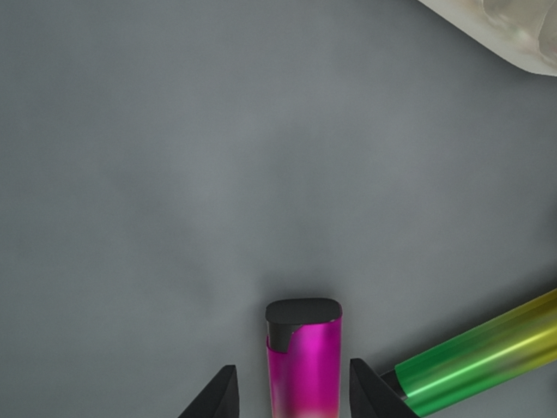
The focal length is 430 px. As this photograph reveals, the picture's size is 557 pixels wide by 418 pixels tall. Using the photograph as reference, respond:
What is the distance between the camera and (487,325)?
119 millimetres

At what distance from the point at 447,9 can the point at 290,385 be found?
0.10 metres

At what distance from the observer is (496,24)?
0.07 metres

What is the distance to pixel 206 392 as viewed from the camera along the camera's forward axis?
0.303 feet

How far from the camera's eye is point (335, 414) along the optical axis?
5.09 inches

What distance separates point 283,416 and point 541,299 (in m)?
0.08

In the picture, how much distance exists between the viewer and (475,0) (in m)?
0.07

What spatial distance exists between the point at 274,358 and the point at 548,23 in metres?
0.10

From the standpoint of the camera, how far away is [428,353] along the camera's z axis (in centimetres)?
12.4

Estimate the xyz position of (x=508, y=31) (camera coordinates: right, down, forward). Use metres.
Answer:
(0.042, -0.032, 0.075)

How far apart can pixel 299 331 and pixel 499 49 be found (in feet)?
0.26

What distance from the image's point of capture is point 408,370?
124mm

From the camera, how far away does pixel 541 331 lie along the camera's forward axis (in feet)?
0.37

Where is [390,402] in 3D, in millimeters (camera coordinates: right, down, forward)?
(22, 38, 81)

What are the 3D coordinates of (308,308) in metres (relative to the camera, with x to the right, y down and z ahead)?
(0.008, 0.027, 0.114)

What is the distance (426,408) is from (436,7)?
0.365 feet

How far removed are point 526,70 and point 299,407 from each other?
4.22 inches

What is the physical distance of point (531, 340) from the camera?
11.3cm
